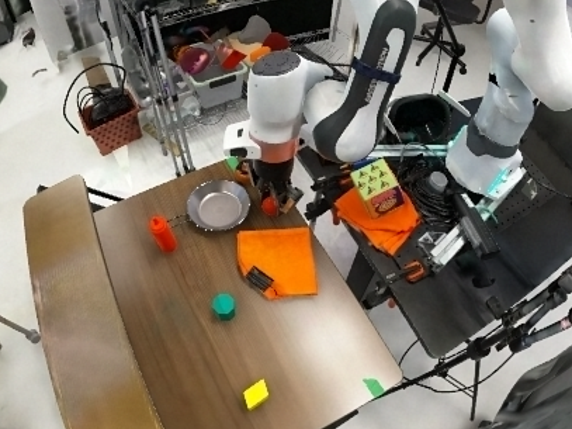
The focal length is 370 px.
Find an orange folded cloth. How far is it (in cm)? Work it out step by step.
Pixel: (281, 274)
Opposite edges: (240, 266), (313, 261)
Apparent size = √((313 - 240)² + (266 - 261)²) = 73 px
True size ≈ 14.1 cm
Depth = focal length × true size / apparent size = 370 × 14.1 / 73 = 71.5 cm
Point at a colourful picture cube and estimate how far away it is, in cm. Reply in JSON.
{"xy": [371, 189], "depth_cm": 70.3}
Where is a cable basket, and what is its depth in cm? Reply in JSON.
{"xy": [104, 116], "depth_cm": 164.8}
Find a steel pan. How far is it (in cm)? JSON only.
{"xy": [231, 200], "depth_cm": 81.5}
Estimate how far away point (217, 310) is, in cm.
64.6
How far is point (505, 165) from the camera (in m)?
0.684
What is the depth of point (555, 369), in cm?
64.4
